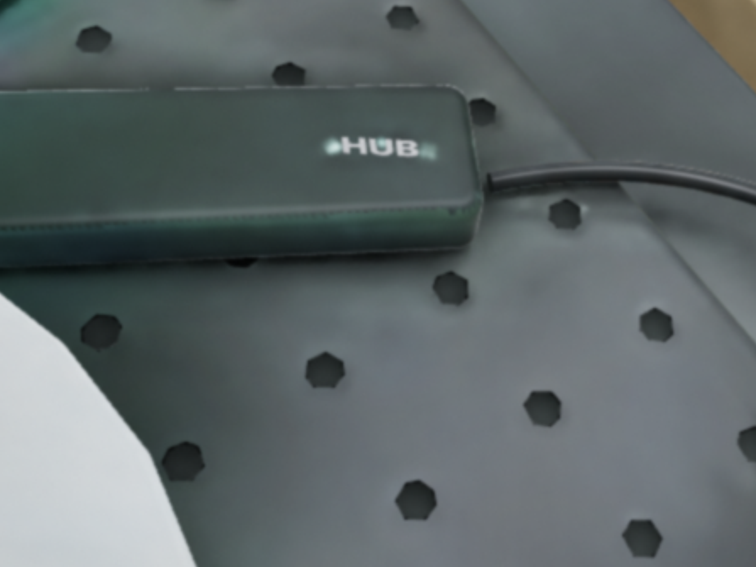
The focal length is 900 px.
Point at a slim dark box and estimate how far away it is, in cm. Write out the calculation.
Pixel: (107, 159)
Edge pixels: (206, 88), (209, 258)
Span in the image = sqrt((209 - 206)^2 + (258 - 88)^2) = 170 px
Actual span ≈ 2.8 cm
Depth = focal length * actual span / span in the image = 900 * 2.8 / 170 = 14.8 cm
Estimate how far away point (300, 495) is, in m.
0.137
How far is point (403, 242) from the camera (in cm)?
15.0
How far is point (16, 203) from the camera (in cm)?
13.6
